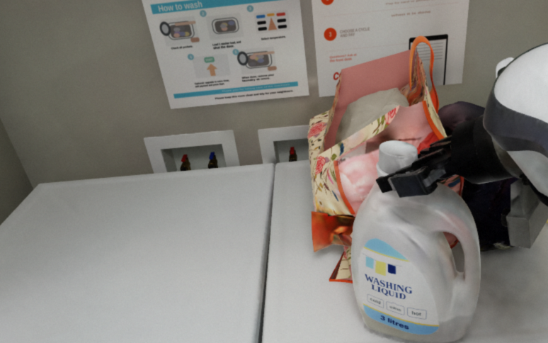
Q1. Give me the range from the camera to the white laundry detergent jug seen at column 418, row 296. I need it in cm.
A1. 64.2 cm

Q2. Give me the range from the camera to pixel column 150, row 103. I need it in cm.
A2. 135.4 cm

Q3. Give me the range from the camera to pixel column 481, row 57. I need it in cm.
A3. 122.5 cm

